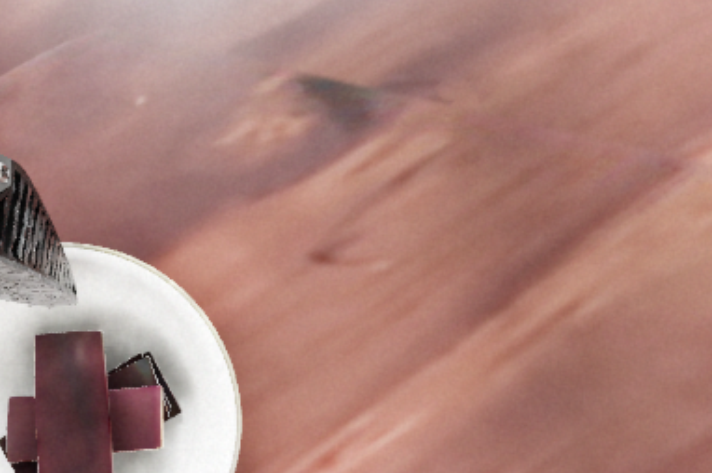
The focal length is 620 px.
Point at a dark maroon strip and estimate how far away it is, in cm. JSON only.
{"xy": [62, 388], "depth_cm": 20.9}
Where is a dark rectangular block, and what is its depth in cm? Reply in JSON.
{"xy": [136, 375], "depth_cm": 21.6}
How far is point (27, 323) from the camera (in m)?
0.218
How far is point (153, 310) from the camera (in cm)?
20.8
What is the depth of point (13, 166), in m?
0.148
